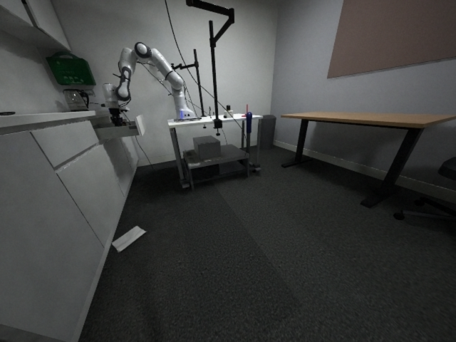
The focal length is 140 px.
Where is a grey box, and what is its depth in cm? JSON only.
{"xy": [204, 145], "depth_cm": 157.1}
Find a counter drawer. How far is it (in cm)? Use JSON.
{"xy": [102, 132], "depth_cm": 113.5}
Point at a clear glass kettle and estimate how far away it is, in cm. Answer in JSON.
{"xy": [73, 95], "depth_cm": 158.1}
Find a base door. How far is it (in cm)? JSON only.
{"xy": [102, 205], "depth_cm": 94.4}
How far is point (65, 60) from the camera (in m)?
1.59
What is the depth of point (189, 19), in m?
1.97
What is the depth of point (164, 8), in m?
1.83
